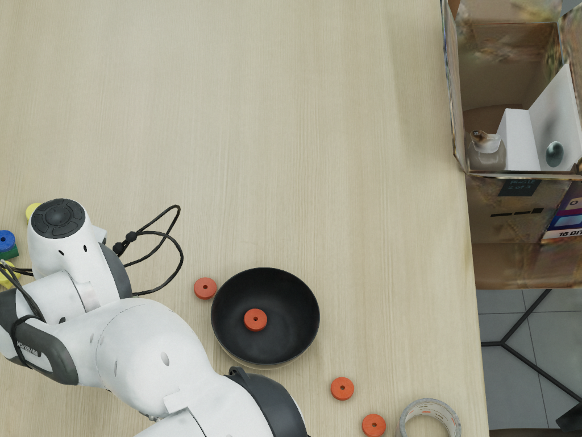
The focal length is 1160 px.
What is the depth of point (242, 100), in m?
2.104
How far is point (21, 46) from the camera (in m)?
2.134
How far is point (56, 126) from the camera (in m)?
2.045
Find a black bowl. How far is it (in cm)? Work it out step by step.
Pixel: (267, 285)
Edges: (211, 318), (319, 318)
Size in the image = 319 − 211 = 108 px
Actual size ≈ 17.1 cm
Depth = focal length × actual size ÷ size in the image = 1160 × 17.1 ÷ 108 = 183.7 cm
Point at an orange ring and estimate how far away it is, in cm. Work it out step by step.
Pixel: (369, 432)
Edges: (361, 425), (385, 425)
Size in the image = 385 − 361 = 24 px
Actual size ≈ 3.8 cm
Depth = focal length × actual size ÷ size in the image = 1160 × 3.8 ÷ 24 = 183.7 cm
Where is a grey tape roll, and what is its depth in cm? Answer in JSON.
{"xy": [421, 408], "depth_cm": 178.0}
